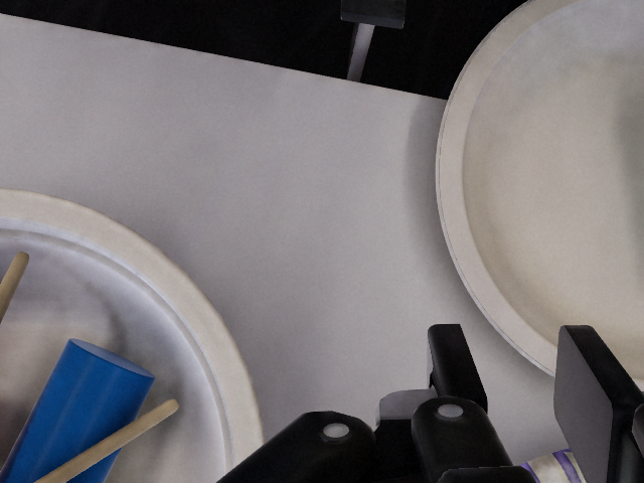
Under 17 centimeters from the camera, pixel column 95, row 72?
no
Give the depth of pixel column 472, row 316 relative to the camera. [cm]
26.4 centimeters
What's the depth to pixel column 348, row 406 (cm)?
25.9 centimeters
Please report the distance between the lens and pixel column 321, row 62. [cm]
105.8 centimeters
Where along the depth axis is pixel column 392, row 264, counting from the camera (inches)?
10.5 inches
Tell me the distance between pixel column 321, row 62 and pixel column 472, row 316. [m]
0.842 meters
